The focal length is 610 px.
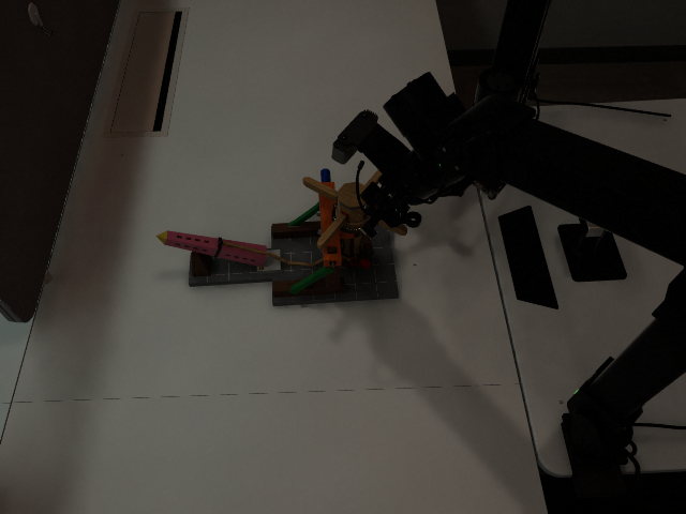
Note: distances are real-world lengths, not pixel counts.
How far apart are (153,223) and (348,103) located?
435 millimetres

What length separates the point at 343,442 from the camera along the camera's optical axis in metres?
0.800

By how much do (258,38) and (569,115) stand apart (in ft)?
2.129

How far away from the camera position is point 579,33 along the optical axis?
2.294 metres

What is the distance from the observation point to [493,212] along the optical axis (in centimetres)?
102.5

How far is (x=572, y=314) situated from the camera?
0.913 metres

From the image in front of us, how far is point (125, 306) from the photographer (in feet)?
2.994

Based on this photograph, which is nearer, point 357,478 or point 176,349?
point 357,478

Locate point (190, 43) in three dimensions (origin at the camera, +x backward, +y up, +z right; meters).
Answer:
(-1.265, 0.446, -0.319)

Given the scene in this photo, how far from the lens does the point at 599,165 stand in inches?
19.77

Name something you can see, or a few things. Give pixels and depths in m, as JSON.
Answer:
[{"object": "cable hatch lid", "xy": [142, 74], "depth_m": 1.210}]

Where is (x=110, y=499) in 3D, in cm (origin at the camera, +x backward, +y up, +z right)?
(-75.8, -30.4, -29.0)

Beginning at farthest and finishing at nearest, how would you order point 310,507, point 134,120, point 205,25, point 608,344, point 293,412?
point 205,25 → point 134,120 → point 608,344 → point 293,412 → point 310,507

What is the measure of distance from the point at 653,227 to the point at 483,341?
17.29 inches

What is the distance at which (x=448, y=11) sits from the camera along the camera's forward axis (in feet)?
7.185

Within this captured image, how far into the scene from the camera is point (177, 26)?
1.297 metres

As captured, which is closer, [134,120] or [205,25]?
[134,120]

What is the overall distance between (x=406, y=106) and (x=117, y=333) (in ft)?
1.784
